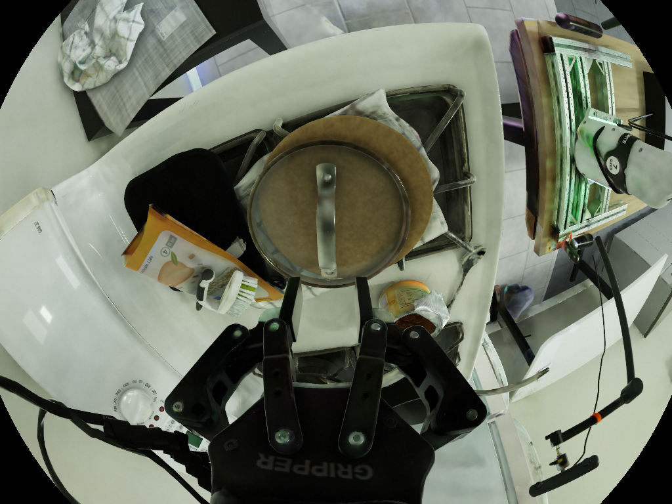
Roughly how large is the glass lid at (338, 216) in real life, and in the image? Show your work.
Physical span ≈ 16.3 cm
Edge pixels: (249, 198), (408, 230)
Apparent span = √((408 − 249)² + (230 − 198)²) = 162 px
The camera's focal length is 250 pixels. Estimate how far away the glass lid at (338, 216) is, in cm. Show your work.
Depth = focal length × physical span / apparent span = 250 × 16.3 / 162 = 25.2 cm
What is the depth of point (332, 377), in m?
0.426
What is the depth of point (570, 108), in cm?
30.3
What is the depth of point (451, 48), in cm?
18.9
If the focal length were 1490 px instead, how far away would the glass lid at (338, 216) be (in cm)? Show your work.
Depth = focal length × physical span / apparent span = 1490 × 16.3 / 162 = 149.9 cm
